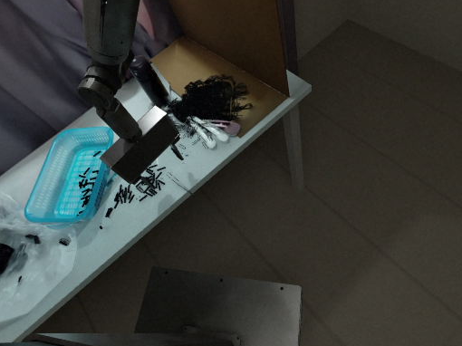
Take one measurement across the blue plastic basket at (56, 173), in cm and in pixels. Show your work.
True span ≈ 29.2 cm
Opposite edges: (56, 222), (88, 127)
Span in the image = sqrt((88 - 56)^2 + (222 - 127)^2) = 100 px
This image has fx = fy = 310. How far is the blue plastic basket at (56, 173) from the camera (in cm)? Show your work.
Distance = focal length * true span / span in the image = 310 * 29.2 / 100 = 90.5 cm
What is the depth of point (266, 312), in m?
0.949
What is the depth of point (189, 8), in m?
0.954
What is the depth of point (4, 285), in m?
0.788
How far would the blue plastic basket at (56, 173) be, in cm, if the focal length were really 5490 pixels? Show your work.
Distance = focal length * true span / span in the image = 5490 * 29.2 / 100 = 1603.1 cm
